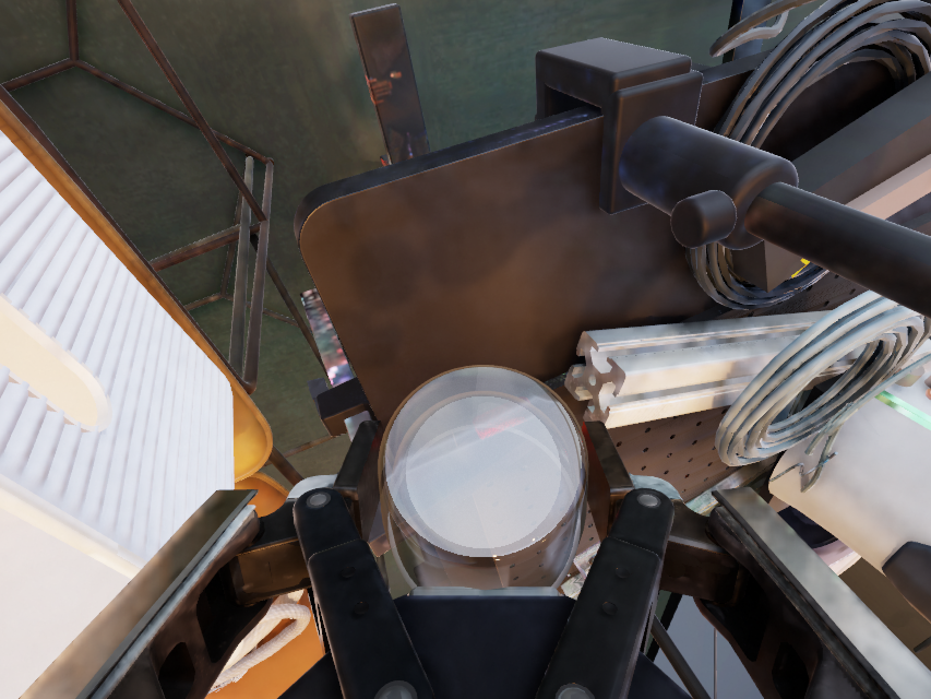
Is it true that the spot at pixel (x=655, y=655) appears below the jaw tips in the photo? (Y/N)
Y
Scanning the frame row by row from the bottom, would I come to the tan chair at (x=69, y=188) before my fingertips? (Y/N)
N
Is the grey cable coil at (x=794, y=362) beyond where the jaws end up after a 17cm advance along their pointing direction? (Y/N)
N
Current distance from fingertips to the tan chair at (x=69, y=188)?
24.6cm
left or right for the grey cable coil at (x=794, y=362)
Right
